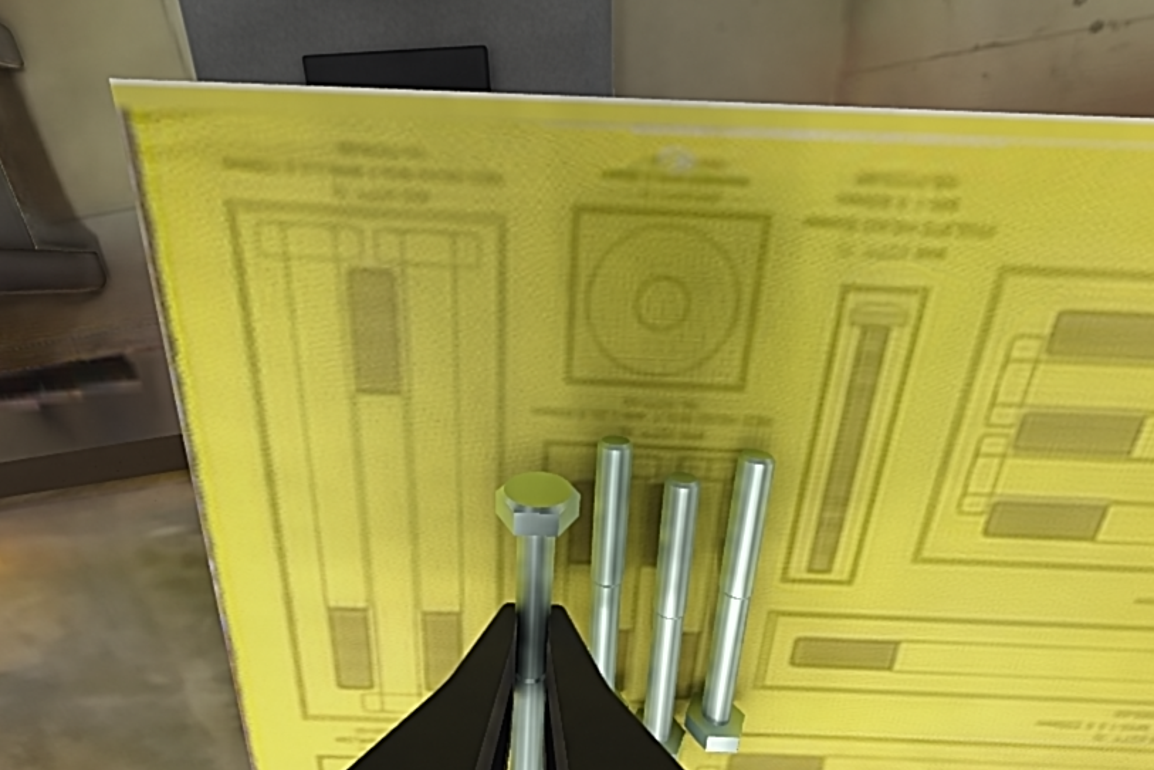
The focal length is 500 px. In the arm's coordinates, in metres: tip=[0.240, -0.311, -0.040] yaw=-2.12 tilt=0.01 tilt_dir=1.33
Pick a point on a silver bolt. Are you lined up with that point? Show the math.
Silver bolt: pixel (660, 695)
Going straight down, the gripper lands at: (536, 577)
Offset right in the picture ≈ 0.032 m
Offset up in the picture ≈ -0.025 m
Picture right, in the arm's axes = (cos(yaw), sin(yaw)) = (cos(-2.12), sin(-2.12)) = (-0.522, -0.853)
Picture up, in the arm's axes = (-sin(yaw), cos(yaw)) = (0.853, -0.522)
Move = offset right · picture right + offset up · picture up = 0.032 · (-0.522, -0.853) + (-0.025) · (0.853, -0.522) = (-0.038, -0.014) m
Target = tip + move = (0.240, -0.311) + (-0.038, -0.014) = (0.202, -0.325) m
Length of the move = √((-0.038)² + (-0.014)²) = 0.040 m
Lined up (within 0.02 m)? 0.040 ≥ 0.02, so no
